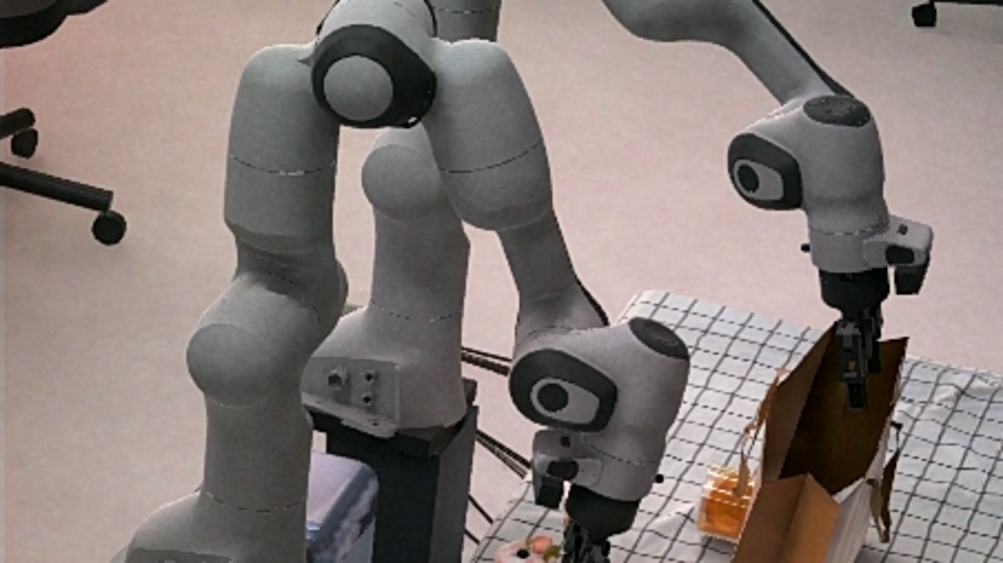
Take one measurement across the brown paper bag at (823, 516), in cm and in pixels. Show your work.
Physical span ≈ 18.5 cm
Opposite edges: (730, 494), (889, 532)
Span in the image = √((889 − 730)² + (532 − 494)²) = 163 px
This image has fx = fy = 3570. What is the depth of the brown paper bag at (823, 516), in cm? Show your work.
Depth = focal length × physical span ÷ span in the image = 3570 × 18.5 ÷ 163 = 405.2 cm
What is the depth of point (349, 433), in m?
4.20
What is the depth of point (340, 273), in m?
3.72
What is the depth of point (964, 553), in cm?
414.9
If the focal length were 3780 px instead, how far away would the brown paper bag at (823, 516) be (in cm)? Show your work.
Depth = focal length × physical span ÷ span in the image = 3780 × 18.5 ÷ 163 = 429.0 cm
